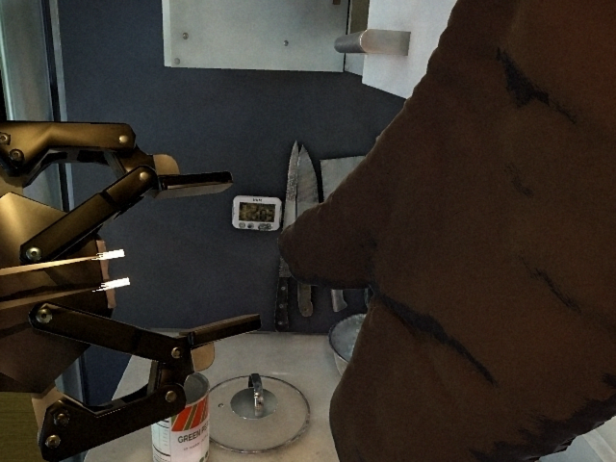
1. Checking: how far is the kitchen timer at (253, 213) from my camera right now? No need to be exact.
It's about 87 cm away.
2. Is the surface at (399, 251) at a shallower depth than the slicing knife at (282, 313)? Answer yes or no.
yes
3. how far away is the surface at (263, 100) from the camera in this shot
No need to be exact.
84 cm.
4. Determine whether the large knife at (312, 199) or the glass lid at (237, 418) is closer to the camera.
The glass lid, it seems.
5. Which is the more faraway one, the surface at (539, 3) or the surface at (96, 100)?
The surface at (96, 100) lies farther out.
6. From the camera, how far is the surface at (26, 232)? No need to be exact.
Close to 21 cm.
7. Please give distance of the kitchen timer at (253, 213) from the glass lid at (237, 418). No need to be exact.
They're about 34 cm apart.
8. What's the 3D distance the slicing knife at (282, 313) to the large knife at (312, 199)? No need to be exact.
Just about 23 cm.
